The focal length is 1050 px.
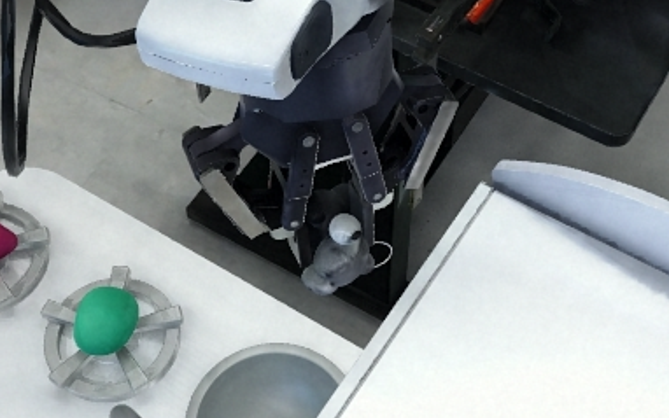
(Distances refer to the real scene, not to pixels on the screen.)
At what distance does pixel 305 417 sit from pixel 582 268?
480 mm

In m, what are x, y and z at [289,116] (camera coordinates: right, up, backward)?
(-0.020, 0.042, -0.475)

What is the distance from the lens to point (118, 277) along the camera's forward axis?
3.448ft

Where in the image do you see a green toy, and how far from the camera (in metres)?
[118, 313], 0.978 metres

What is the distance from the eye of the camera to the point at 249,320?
1.051 meters

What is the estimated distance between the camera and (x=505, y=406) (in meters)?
0.592

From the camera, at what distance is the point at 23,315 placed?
105.9 cm

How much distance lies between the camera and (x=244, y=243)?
62.97 inches

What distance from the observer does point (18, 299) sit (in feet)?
3.487

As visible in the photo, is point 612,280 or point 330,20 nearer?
point 330,20

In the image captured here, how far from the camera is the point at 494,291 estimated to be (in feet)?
2.077

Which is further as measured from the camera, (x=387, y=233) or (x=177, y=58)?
(x=387, y=233)

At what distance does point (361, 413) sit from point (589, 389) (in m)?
0.132

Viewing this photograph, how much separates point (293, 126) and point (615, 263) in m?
0.248

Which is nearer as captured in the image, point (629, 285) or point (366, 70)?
point (366, 70)

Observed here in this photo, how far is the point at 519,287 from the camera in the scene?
0.634 m

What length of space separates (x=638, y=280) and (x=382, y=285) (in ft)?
2.827

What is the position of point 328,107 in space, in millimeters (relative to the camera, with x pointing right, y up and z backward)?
(-3, 45, -470)
